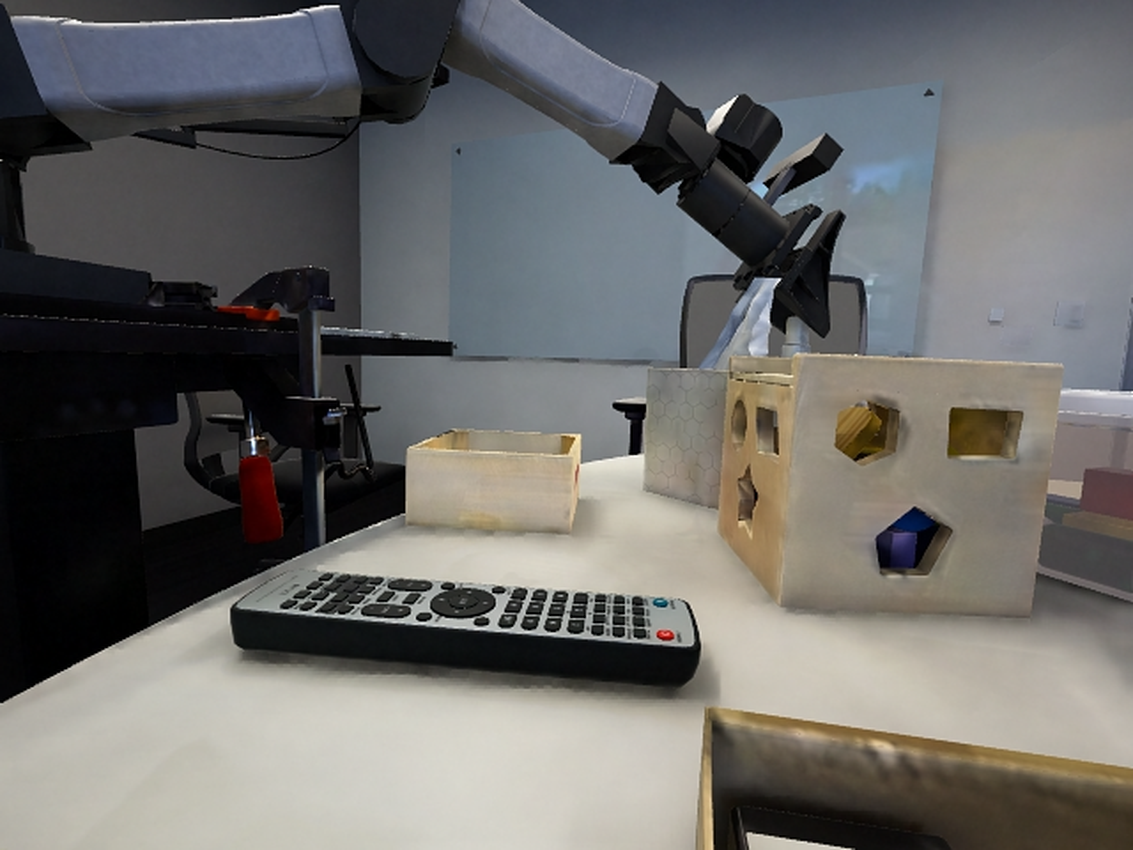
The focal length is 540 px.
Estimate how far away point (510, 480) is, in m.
0.422
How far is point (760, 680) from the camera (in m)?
0.234
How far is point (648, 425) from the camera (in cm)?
57.0
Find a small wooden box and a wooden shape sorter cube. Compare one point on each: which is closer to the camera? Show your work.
Small wooden box: pixel (448, 489), depth ≈ 42.7 cm
Wooden shape sorter cube: pixel (808, 487), depth ≈ 29.6 cm
Comparison: 29.6 < 42.7
Closer to the camera: wooden shape sorter cube
